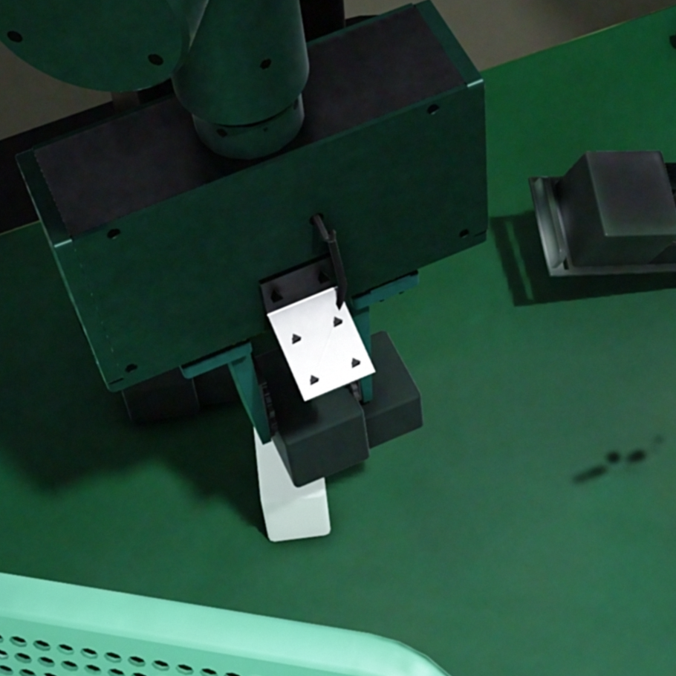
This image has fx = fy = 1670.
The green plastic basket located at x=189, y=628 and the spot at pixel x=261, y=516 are 14.4 cm apart.
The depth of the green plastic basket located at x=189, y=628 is 67.5 cm.
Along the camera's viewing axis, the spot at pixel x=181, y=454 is 83.5 cm out.
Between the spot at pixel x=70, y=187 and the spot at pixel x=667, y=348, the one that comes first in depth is the spot at pixel x=70, y=187.
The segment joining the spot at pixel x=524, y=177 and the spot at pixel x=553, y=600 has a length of 24.9 cm.
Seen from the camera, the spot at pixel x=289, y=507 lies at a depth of 77.5 cm.
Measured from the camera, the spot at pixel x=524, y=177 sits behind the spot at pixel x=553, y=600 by 13.2 cm.
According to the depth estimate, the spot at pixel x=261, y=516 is 81.4 cm from the camera.
